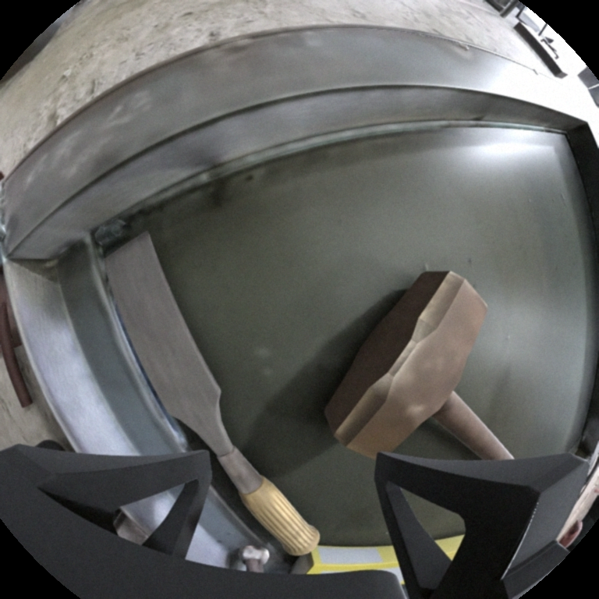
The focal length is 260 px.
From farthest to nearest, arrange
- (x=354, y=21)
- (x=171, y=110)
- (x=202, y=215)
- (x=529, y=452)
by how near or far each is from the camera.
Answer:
(x=354, y=21) > (x=529, y=452) > (x=202, y=215) > (x=171, y=110)

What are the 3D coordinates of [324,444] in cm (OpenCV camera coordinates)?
(1.7, 9.8, 15.3)

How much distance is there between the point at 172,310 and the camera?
12.6cm

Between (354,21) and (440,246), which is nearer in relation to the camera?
(440,246)

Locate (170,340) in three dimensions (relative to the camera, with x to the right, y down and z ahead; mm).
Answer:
(-70, 22, 126)

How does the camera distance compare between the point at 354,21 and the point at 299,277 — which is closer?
the point at 299,277

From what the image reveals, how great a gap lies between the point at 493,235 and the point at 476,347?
8.8cm

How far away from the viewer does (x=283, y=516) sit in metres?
0.128

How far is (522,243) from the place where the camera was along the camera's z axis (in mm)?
160

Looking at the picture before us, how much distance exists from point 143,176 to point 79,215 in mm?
43

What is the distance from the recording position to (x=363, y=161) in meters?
0.138

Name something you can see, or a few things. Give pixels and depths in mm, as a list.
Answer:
- wooden handled steel chisel (164, 323): 126 mm
- brown hammer (438, 306): 108 mm

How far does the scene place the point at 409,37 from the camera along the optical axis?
0.277 feet

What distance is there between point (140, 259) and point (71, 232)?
0.163 feet

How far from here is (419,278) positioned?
0.136m

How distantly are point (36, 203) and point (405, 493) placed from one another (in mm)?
331

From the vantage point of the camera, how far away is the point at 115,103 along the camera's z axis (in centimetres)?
7.3

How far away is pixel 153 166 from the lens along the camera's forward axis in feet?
0.308
